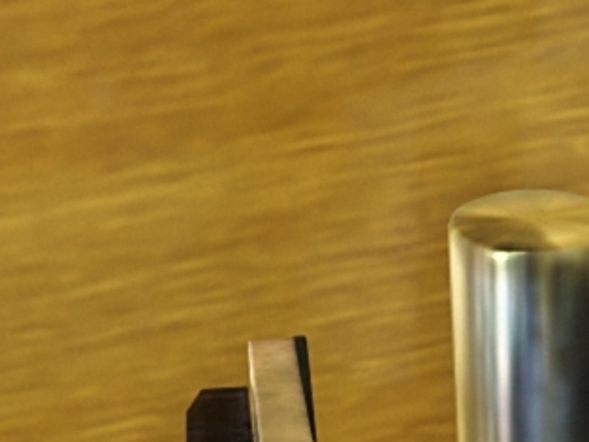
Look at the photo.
> Range to the surface at (102, 369)?
A. 12.4 cm
B. 7.3 cm
C. 35.8 cm
D. 21.1 cm
D
> How far from the surface at (91, 330) is the surface at (445, 418)?
A. 2.6 cm
B. 5.6 cm
B
> how far apart the surface at (102, 369) and the surface at (343, 433)
A. 2.1 cm
B. 3.8 cm
C. 6.9 cm
D. 1.2 cm
B
